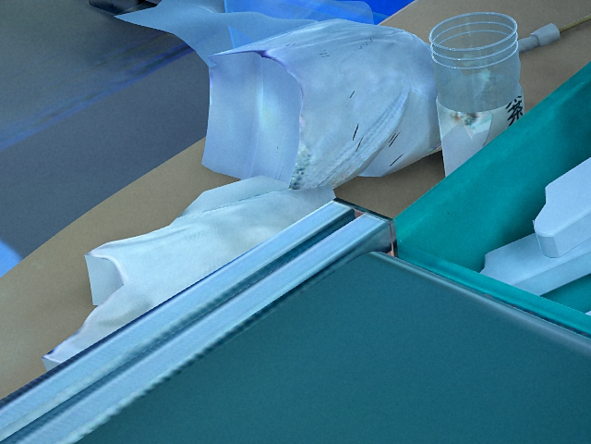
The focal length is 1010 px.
**What distance is the wooden stick located at <533, 43> from the camera at (centimetres)? Roughly is fine. Use a full sentence.**
The distance between the lens and the wooden stick located at <533, 43> is 87 centimeters.

**The spot at pixel <572, 265> or the spot at pixel <511, 415>, which one's closer? Use a full sentence.**
Between the spot at pixel <511, 415> and the spot at pixel <572, 265>, the lens is nearest to the spot at pixel <511, 415>.

**Say the depth of the spot at pixel <217, 255>. Report lengths in centimetres. Roughly is fine. Use a full sentence.**
Relative to the camera, the spot at pixel <217, 255> sits at a depth of 65 centimeters.

**Does the spot at pixel <440, 395> fall at a range of less than 20 centimeters from the camera?**
Nope

**Which is farther out, the spot at pixel <262, 416> or the spot at pixel <290, 159>? Use a full sentence.**
Of the two, the spot at pixel <262, 416> and the spot at pixel <290, 159>, the farther is the spot at pixel <290, 159>.

